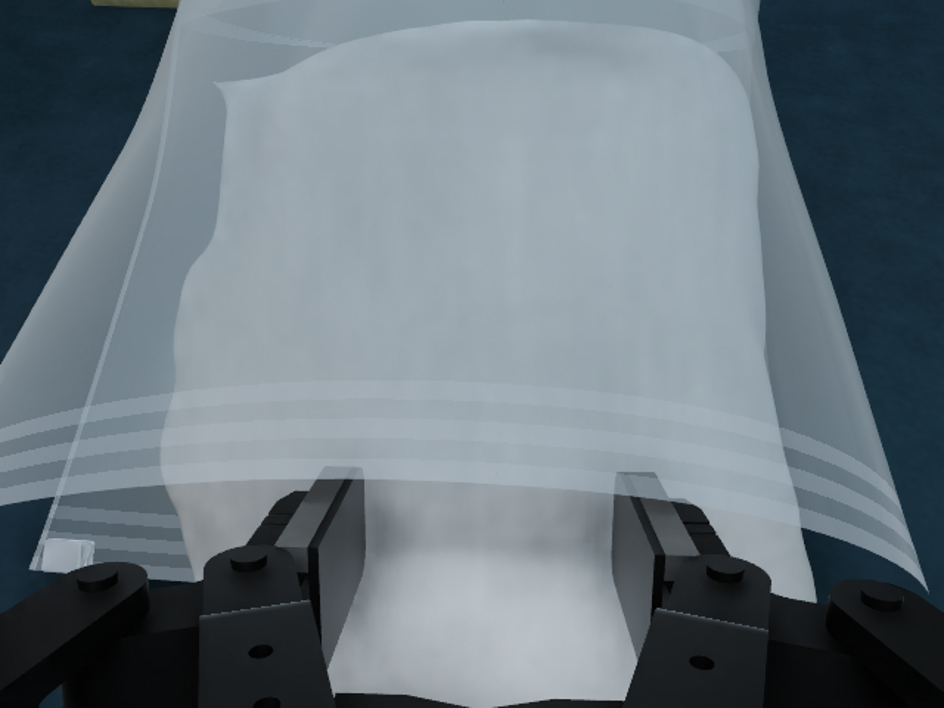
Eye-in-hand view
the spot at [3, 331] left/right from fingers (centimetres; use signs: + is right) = -17.0
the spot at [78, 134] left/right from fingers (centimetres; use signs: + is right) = -18.0
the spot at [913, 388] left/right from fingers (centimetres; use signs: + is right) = 13.4
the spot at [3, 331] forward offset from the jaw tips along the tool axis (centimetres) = 13.0
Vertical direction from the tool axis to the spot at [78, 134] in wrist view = up
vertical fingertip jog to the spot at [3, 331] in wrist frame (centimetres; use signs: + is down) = -1.0
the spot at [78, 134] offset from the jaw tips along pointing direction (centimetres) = 21.7
